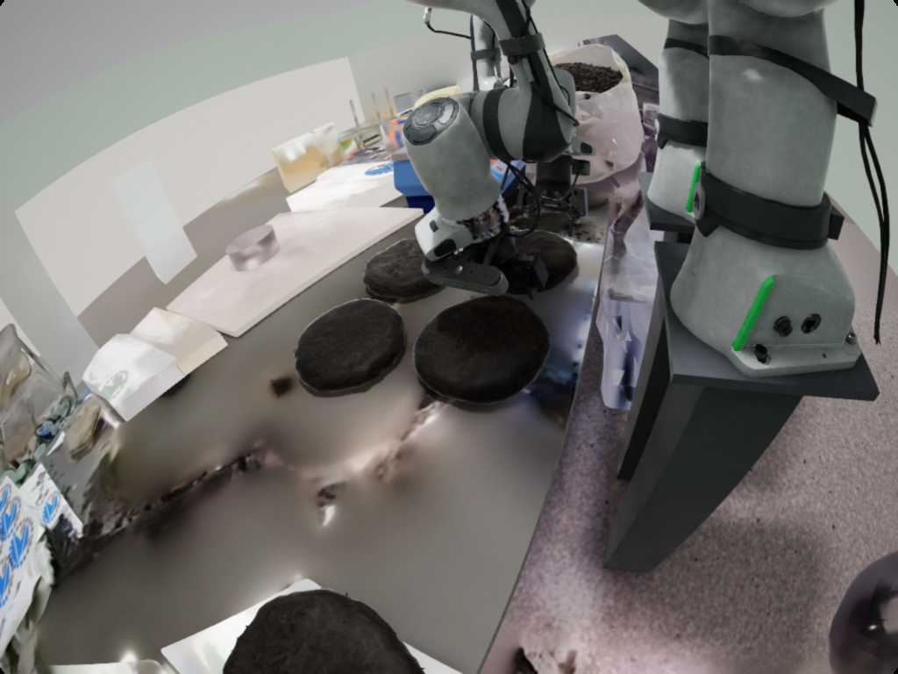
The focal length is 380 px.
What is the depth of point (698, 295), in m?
0.291
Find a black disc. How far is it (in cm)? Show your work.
Position in the image: (376, 336)
Edges: (298, 376), (400, 316)
Size in pixels = sqrt((400 - 298)^2 + (376 - 316)^2) = 118 px
Real size ≈ 19.8 cm
Depth = focal length * real size / size in pixels = 380 * 19.8 / 118 = 63.8 cm
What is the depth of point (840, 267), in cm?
20.7
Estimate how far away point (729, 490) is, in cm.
43.6
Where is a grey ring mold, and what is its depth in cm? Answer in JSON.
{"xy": [254, 251], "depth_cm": 95.4}
